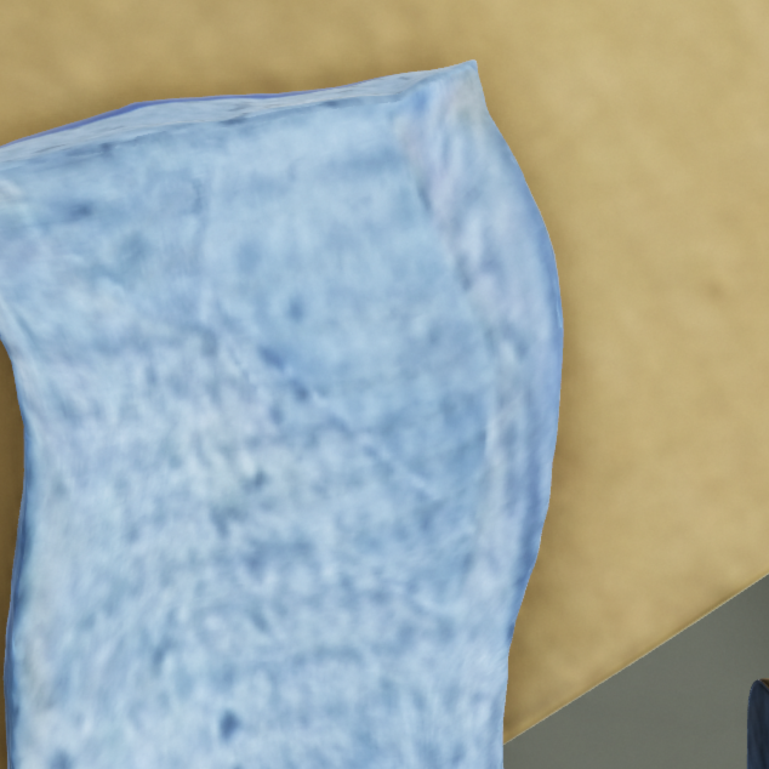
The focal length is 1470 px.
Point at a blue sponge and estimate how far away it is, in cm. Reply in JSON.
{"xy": [260, 546], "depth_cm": 16.6}
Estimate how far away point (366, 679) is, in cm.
16.7
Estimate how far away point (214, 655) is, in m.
0.167
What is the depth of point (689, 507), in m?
0.187
